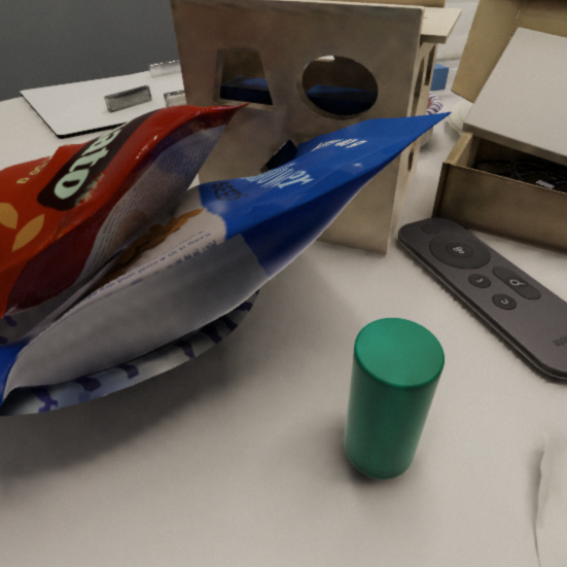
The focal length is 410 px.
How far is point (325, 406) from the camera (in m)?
0.187
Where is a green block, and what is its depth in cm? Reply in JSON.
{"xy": [380, 429], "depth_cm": 14.0}
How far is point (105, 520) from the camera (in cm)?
14.9
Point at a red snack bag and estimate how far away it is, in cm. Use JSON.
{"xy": [94, 183], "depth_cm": 15.2}
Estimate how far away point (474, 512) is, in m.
0.153
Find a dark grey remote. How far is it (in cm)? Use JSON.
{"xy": [545, 345], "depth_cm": 20.8}
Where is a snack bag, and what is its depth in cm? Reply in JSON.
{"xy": [130, 302], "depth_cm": 12.9}
